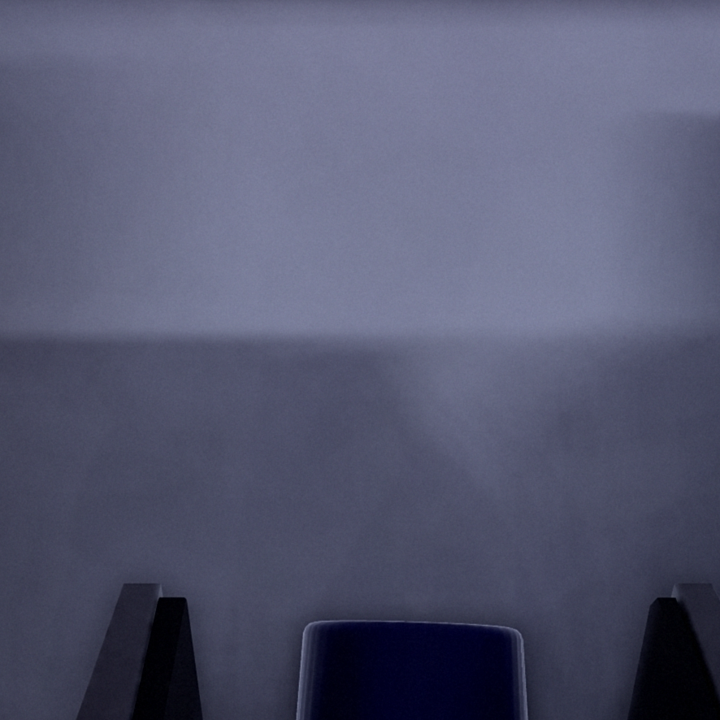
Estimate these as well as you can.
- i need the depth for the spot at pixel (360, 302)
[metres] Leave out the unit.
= 0.161
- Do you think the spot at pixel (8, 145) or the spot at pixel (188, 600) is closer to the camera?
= spot at pixel (188, 600)
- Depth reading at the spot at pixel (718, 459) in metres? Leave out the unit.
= 0.153
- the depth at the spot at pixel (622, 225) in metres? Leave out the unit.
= 0.165
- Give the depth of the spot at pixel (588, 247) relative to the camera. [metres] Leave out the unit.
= 0.164
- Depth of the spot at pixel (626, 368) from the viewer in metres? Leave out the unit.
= 0.158
